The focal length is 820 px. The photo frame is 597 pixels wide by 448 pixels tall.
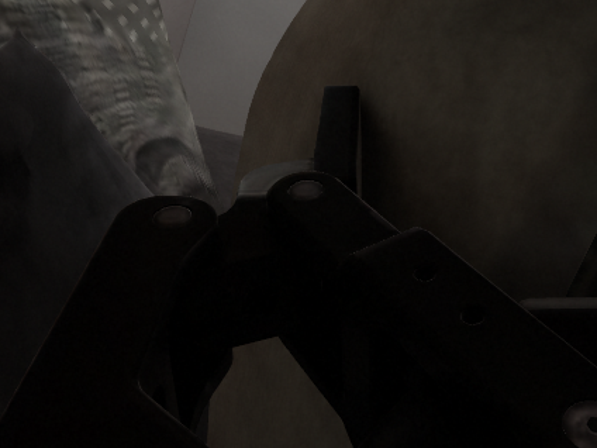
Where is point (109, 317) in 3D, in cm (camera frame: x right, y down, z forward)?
(-2.1, 1.0, 9.9)

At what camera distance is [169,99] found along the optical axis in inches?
36.58

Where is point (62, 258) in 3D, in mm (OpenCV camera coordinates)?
(-131, 17, 490)

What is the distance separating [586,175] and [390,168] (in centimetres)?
3.8

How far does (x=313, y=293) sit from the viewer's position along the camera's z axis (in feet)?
0.404

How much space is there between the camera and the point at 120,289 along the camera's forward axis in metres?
0.103

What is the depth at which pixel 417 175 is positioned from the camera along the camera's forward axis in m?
0.140

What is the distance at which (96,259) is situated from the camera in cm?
10.9

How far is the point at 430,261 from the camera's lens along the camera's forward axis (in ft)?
0.317

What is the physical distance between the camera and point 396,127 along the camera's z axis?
0.144 m

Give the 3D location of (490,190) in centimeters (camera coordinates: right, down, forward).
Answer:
(3.1, -0.5, 13.0)

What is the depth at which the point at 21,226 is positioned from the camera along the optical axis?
455 millimetres

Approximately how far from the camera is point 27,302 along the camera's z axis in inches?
17.12
